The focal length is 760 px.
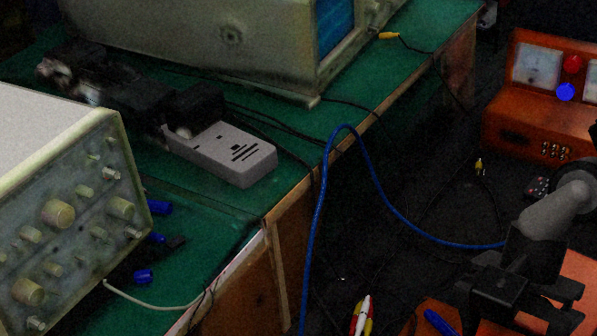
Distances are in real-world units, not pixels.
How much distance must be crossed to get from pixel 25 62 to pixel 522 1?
2.447ft

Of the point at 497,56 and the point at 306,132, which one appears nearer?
the point at 306,132

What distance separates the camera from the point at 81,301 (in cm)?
69.5

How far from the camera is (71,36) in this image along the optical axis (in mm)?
1135

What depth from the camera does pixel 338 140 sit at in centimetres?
86.7

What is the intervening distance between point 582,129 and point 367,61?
310mm

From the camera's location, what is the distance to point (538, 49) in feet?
3.48

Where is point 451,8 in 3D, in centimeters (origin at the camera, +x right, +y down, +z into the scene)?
(22.0, -23.0, 109.4)

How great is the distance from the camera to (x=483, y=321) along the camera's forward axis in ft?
2.84

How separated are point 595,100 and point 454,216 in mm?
261

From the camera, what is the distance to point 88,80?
0.94m

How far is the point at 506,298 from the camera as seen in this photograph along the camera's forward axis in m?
0.66

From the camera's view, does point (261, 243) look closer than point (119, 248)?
No

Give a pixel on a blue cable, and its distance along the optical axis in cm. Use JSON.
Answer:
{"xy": [313, 227], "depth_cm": 75.2}

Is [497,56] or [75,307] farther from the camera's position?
[497,56]

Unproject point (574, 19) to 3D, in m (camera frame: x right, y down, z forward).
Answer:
(0.415, -0.223, 1.137)

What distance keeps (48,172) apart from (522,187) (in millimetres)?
671

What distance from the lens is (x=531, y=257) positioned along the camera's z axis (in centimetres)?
71.7
